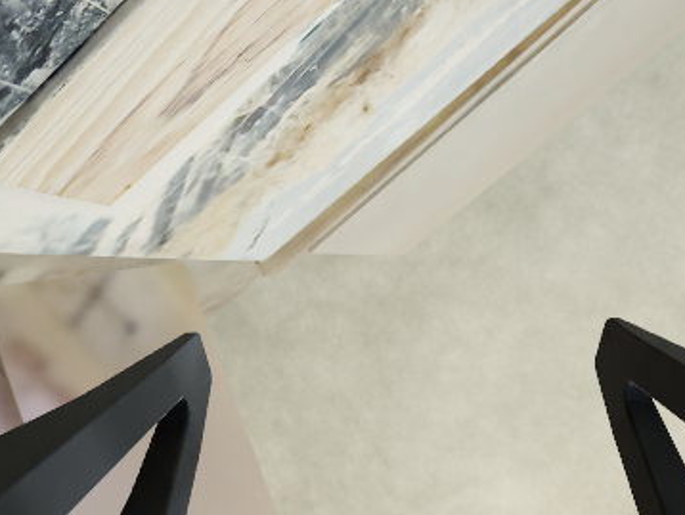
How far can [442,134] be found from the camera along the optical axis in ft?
6.569

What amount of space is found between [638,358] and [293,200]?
1.061 meters

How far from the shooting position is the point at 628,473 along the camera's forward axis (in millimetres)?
99

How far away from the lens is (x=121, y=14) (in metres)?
0.529

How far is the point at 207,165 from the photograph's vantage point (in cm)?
84.2

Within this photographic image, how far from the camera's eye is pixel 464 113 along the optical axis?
1969 millimetres

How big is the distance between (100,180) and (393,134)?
632mm

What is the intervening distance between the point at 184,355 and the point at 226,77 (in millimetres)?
618

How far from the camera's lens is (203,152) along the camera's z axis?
2.645ft

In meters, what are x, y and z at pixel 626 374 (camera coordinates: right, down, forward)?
(0.058, 0.024, 0.099)

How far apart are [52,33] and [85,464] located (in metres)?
0.548

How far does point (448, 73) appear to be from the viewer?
3.444 feet

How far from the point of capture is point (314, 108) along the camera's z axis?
2.878 feet

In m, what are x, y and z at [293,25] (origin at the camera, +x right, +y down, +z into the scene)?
(-0.052, -0.272, 0.660)
